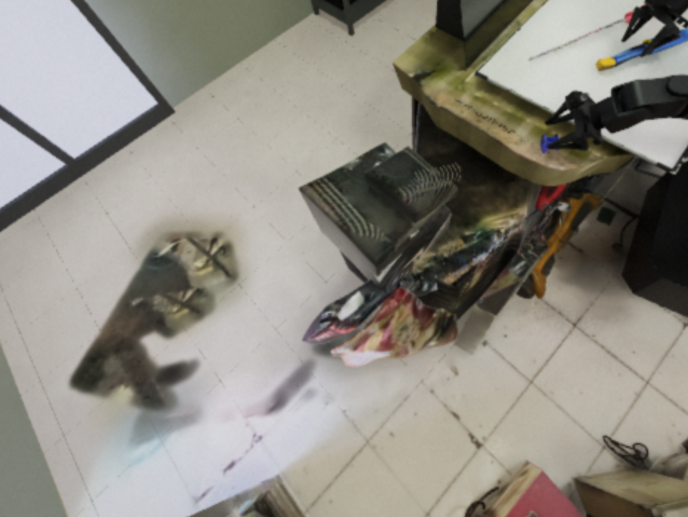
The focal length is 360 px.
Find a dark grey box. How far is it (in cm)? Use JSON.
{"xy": [384, 188], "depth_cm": 100.3}
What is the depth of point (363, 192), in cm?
108.8
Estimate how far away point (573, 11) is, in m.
1.05
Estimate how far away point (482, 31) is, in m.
1.03
